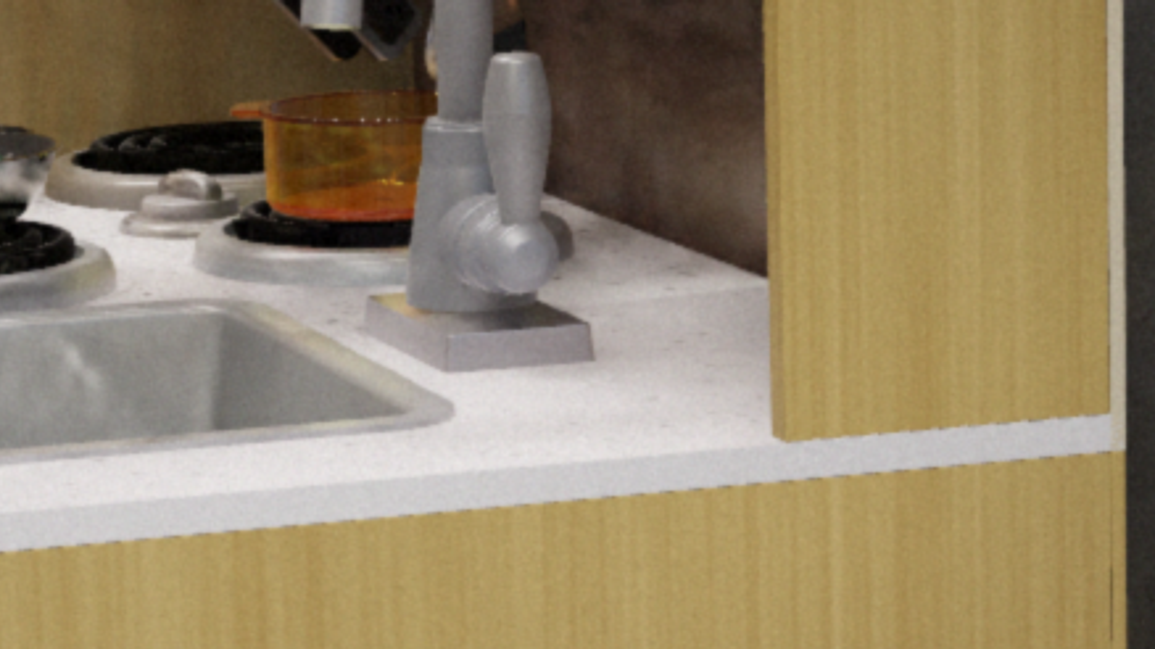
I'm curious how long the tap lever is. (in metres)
0.05
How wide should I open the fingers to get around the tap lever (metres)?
0.02
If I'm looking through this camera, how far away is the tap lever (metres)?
1.94
